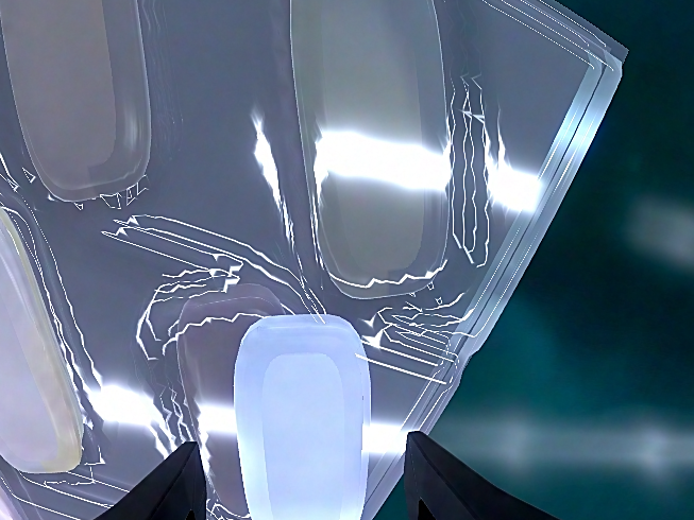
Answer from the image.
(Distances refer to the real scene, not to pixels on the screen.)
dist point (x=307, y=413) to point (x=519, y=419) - 0.069 meters.
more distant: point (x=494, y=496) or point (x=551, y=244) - Point (x=551, y=244).
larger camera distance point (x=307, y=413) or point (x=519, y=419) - Point (x=519, y=419).
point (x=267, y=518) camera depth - 0.124 meters.
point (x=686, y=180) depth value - 0.125 meters.
